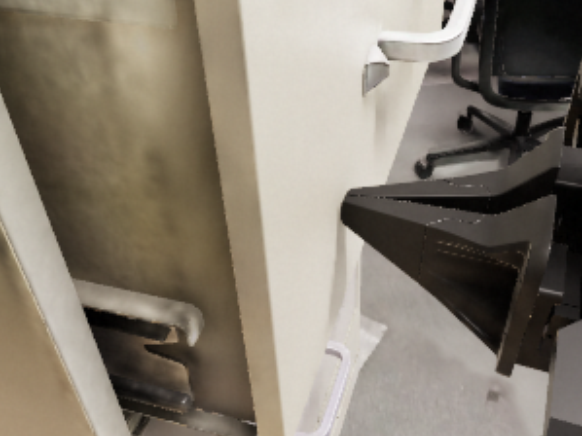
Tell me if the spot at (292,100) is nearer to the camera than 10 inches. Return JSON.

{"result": true}

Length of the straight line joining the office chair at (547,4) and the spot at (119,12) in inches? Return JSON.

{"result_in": 79.1}

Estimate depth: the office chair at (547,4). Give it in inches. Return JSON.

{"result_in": 75.1}

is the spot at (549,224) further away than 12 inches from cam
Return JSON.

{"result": false}

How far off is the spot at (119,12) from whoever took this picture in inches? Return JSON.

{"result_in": 5.7}

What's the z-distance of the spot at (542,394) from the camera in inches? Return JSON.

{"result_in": 69.6}

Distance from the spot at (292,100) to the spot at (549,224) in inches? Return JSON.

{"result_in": 3.3}

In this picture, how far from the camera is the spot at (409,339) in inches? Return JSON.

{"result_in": 76.1}

